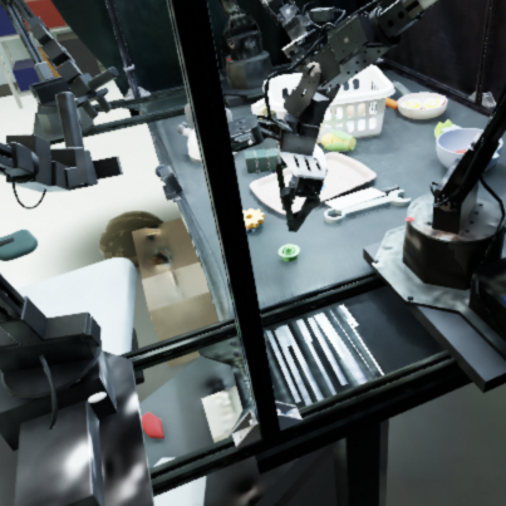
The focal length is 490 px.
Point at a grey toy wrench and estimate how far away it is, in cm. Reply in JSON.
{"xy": [371, 205], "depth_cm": 86.9}
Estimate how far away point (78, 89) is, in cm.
111.2
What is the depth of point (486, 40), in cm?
108.2
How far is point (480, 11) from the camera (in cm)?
110.7
